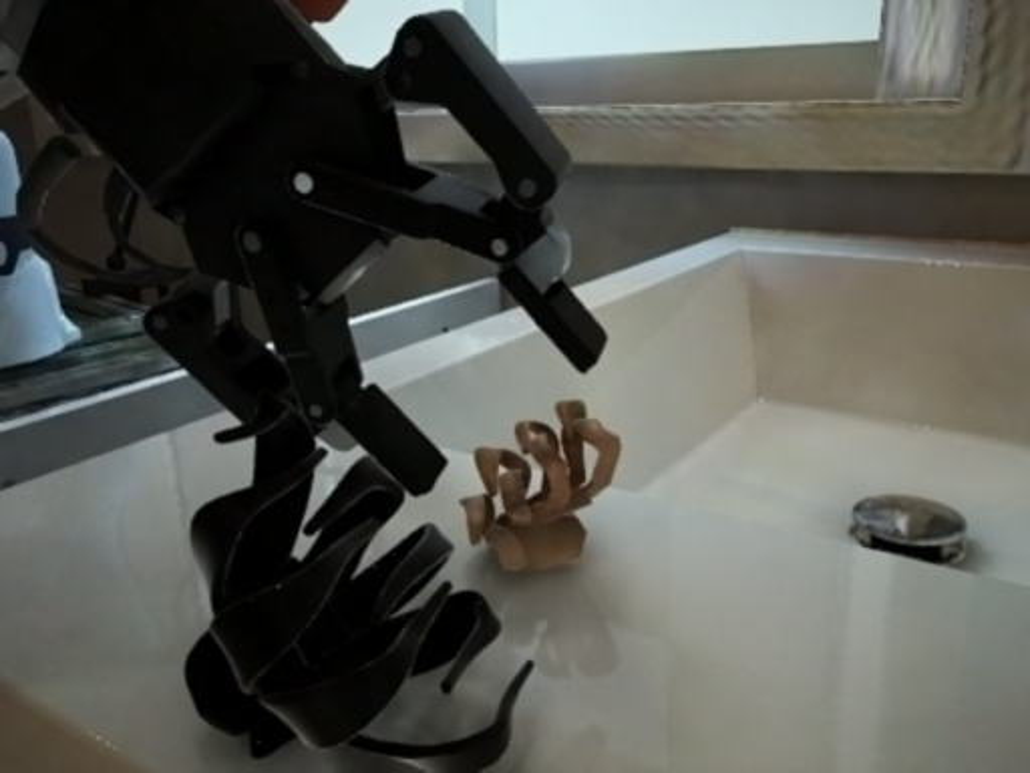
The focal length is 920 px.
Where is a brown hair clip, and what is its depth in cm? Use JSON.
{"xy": [544, 540], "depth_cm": 29.7}
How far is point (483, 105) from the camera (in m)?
0.240
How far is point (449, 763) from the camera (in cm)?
19.5
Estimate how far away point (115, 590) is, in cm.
28.9
